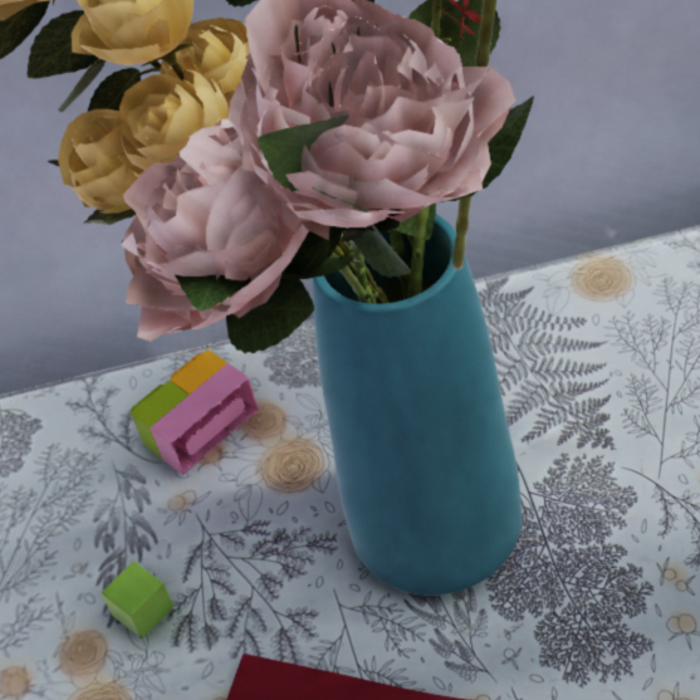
- How much distance lies between the pink flowers @ (312, 153) and the light green cube @ (143, 597), point to point? (in cm) No need to be exact. Return JSON.
- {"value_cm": 40}
- Let me know the depth of the pink flowers @ (312, 153). (in cm) No need to be exact. Return JSON.
- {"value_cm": 40}
- closer to camera: the light green cube @ (143, 597) or the surface at (88, 81)? Return JSON.
- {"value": "surface at (88, 81)"}
- depth from camera for the surface at (544, 140)
(in cm) No need to be exact. Return JSON.
- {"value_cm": 86}
- Can you tell how far the surface at (145, 425) is from the camera? (in cm) No need to be exact. Return JSON.
- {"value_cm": 82}
